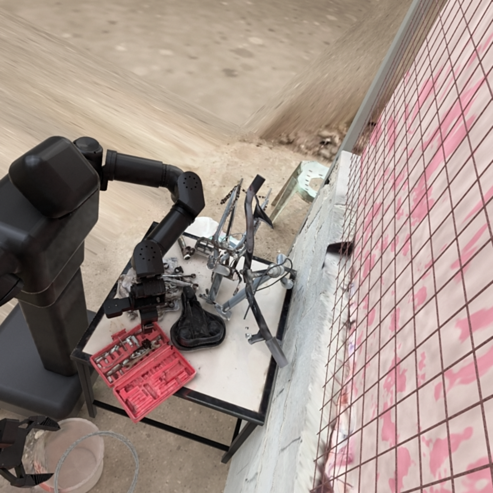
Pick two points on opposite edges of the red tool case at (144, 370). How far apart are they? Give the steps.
Actual size ~ 28.5 cm
Opposite edges: (114, 333), (166, 398)
Size in the image = sqrt((166 - 114)**2 + (398 - 333)**2) = 83 px
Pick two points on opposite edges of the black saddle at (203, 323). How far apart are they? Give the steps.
Actual size ~ 17.3 cm
Opposite edges: (179, 316), (226, 330)
Size in the image = sqrt((226 - 179)**2 + (330 - 316)**2) = 49 px
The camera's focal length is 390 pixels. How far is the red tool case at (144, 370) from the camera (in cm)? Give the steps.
Distance = focal length * actual size / size in the image = 390 * 28.5 / 83 = 133.9 cm
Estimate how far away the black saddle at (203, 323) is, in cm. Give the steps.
Distance = focal length * actual size / size in the image = 390 * 17.3 / 49 = 137.7 cm
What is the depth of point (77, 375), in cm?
162.2
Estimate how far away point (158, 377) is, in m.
1.272
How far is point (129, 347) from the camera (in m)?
1.316
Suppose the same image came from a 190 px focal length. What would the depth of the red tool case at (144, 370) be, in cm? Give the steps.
Distance = focal length * actual size / size in the image = 190 * 28.5 / 83 = 65.2 cm
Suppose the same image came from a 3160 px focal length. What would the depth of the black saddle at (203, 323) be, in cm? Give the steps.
Distance = focal length * actual size / size in the image = 3160 * 17.3 / 49 = 1115.7 cm
